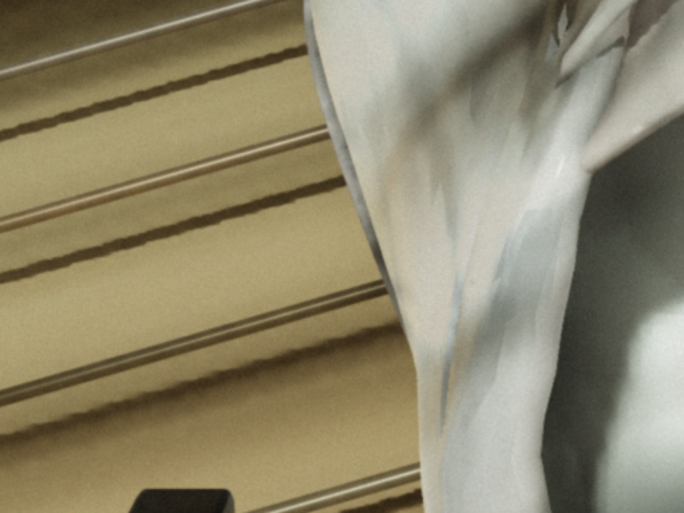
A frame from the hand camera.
By my estimate, the spot at pixel (165, 308) is 272 mm from the camera.
The spot at pixel (680, 201) sits 195 mm from the camera.
For the spot at pixel (208, 42) versus the spot at pixel (344, 118), closer to the camera is the spot at pixel (344, 118).
Comparing the spot at pixel (466, 263) and the spot at pixel (336, 224), the more distant object is the spot at pixel (336, 224).
The camera sees the spot at pixel (632, 336) at a depth of 189 mm.
